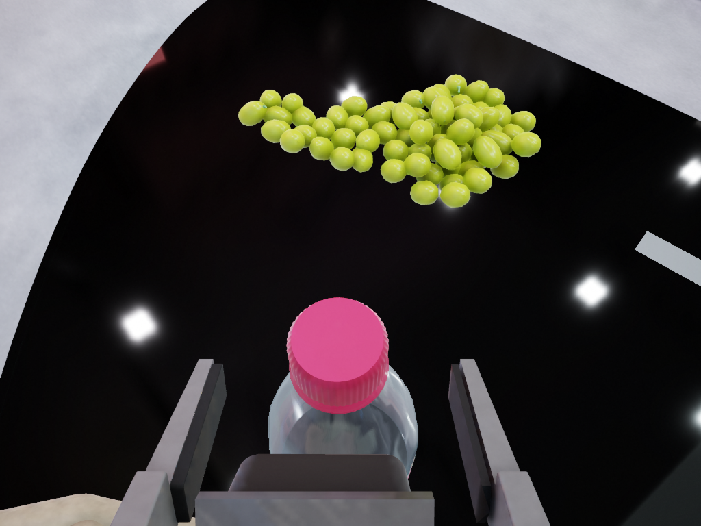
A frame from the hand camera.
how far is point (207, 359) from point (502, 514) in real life The direct distance between point (502, 514) and point (207, 359) works out to 91 mm.
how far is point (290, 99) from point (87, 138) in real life The direct distance between point (87, 138) and point (290, 99) works out to 693 mm.
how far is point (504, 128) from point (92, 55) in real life The direct distance between point (92, 55) and point (504, 128) works out to 996 mm.
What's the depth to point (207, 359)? Along the camera's viewing axis, point (207, 359) is 169 mm out.
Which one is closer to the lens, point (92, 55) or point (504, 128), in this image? Checking point (92, 55) against point (504, 128), the one with less depth is point (504, 128).
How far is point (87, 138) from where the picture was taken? Seen from the camera, point (87, 138) lies at a depth of 1065 mm.
